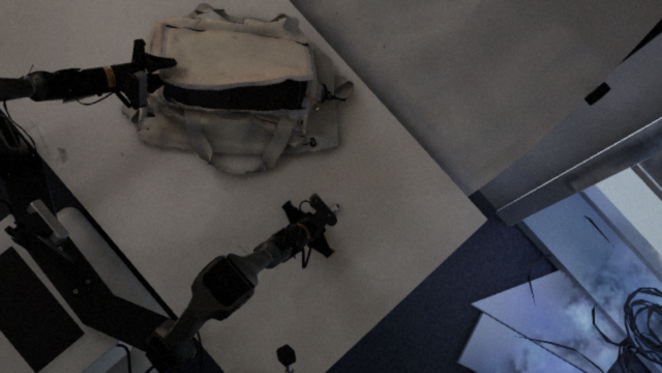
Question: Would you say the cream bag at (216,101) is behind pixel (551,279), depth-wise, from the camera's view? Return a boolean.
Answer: false

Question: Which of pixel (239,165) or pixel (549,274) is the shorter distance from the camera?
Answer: pixel (239,165)

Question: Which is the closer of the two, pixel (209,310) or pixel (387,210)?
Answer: pixel (209,310)

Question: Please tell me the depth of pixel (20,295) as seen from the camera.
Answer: approximately 5.7 ft

